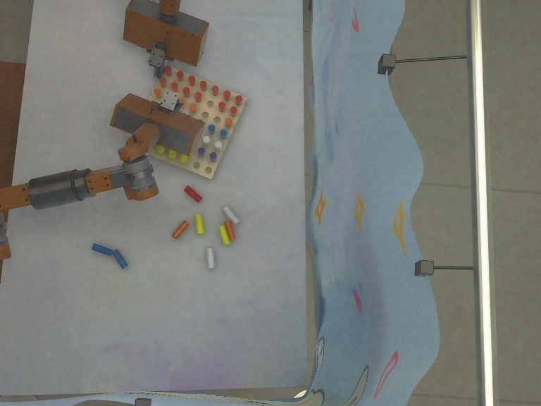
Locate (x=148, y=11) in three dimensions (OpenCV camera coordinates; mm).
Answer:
(-235, -370, 1839)

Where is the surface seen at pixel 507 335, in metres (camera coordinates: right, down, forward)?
(0.672, 0.376, 2.695)

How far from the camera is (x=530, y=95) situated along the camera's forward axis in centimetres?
281.6

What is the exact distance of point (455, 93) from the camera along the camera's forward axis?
9.202 ft

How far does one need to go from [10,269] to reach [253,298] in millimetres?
496

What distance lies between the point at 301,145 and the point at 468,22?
1.035 metres

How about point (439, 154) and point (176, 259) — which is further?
point (439, 154)

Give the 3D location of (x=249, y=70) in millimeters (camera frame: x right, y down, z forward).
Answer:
(-46, -281, 2015)

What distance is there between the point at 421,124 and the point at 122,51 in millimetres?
1086

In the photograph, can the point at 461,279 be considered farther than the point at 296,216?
Yes

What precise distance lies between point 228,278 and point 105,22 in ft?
1.972

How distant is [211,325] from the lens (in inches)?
75.70

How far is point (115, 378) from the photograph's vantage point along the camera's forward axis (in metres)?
1.896

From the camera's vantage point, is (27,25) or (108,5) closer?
(108,5)

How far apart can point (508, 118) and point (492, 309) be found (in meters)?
1.976

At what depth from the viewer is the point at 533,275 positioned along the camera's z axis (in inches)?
107.38

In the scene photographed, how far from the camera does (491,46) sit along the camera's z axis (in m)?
2.835

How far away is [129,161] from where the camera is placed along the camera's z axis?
5.299 ft

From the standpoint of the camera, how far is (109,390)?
189.1 centimetres

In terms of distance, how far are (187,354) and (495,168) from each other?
126.0 centimetres

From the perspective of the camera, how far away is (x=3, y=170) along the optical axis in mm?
2107
